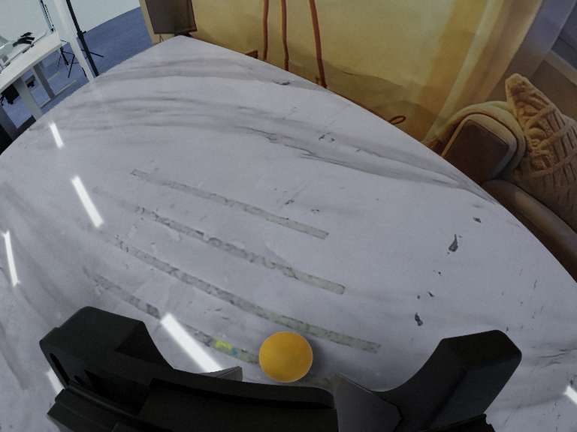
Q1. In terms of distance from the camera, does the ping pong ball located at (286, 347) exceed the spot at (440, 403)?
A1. Yes

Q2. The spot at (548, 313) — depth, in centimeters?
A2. 19

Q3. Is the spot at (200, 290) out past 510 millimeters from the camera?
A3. No

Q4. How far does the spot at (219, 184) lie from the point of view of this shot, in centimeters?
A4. 28

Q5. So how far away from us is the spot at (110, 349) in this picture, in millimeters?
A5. 36

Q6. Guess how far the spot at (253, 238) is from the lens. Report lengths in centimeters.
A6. 25

